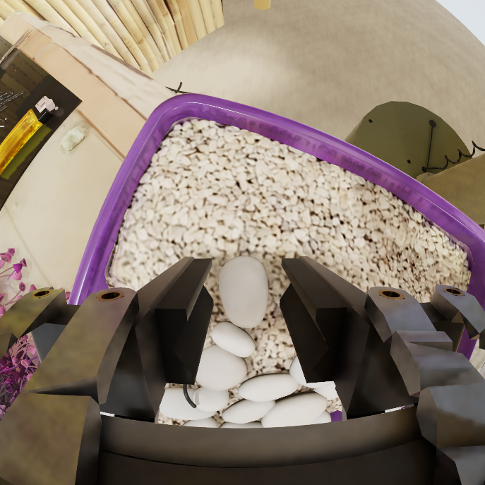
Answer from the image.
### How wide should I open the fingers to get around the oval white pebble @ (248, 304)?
2.1 centimetres

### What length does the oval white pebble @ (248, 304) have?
3.2 centimetres

